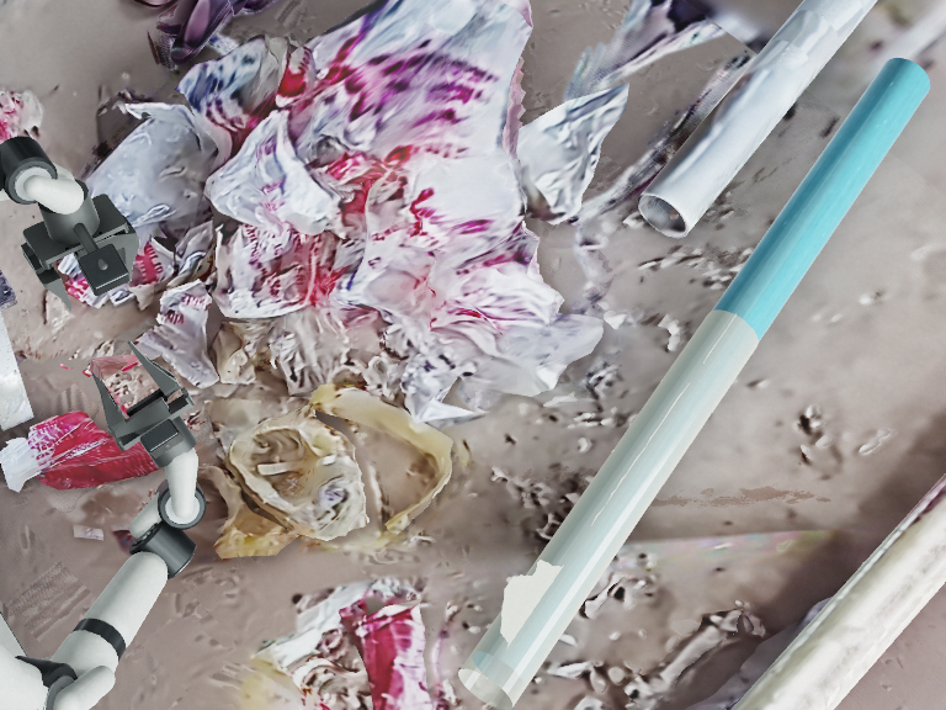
Q1. Tell me how wide the long light blue pipe at column 870, row 128 is. [meters]
A1. roughly 0.08 m

Q2. How far is the long tube at column 513, row 631 from where the picture was taken? [meters]
A2. roughly 2.59 m

Q3. Find the distance between the long tube at column 513, row 631 and the long light blue pipe at column 870, row 128. [meters]
A3. roughly 0.99 m

